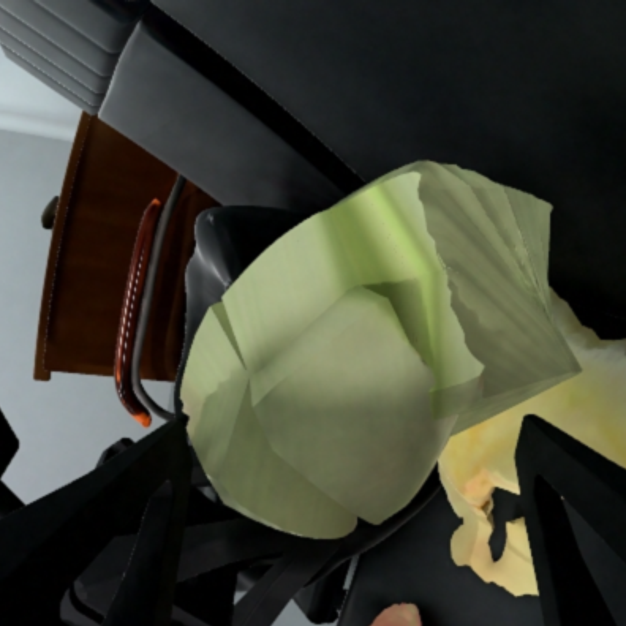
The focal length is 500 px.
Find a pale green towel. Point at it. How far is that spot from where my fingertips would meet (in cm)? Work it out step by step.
Where the fingertips would meet: pixel (352, 439), depth ≈ 11.7 cm
Pale green towel: pixel (426, 301), depth ≈ 10.5 cm
Ahead = object depth − fingertip depth = 10.5 − 11.7 = -1.2 cm
Right of the fingertips ≈ 1.6 cm
Down from the fingertips ≈ -3.1 cm
Total distance = √(ahead² + right² + down²) = √((-1.2)² + 1.6² + (-3.1)²) = 3.7 cm
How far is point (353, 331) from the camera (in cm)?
9.3
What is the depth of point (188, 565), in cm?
12.9
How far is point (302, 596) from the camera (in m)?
0.628
